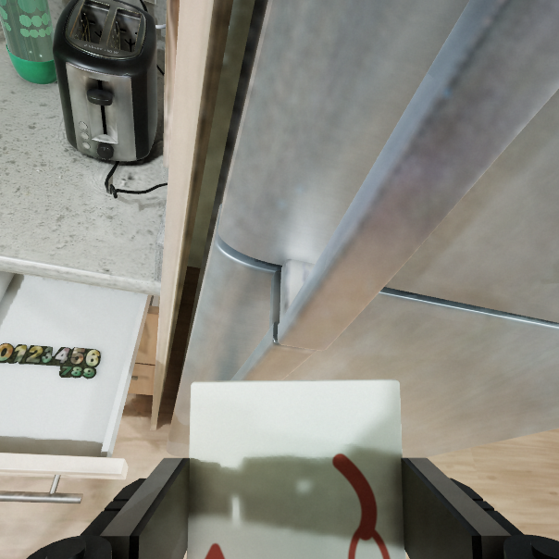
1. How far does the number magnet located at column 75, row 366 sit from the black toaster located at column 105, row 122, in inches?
Estimated: 16.6 inches.
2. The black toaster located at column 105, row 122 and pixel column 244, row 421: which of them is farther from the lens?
the black toaster located at column 105, row 122
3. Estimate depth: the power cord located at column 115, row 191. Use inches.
Close to 22.4 inches.
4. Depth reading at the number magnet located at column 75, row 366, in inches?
About 23.5 inches from the camera.
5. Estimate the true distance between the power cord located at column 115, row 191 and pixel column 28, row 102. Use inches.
Approximately 13.9 inches.
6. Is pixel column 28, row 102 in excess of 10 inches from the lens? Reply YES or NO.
YES
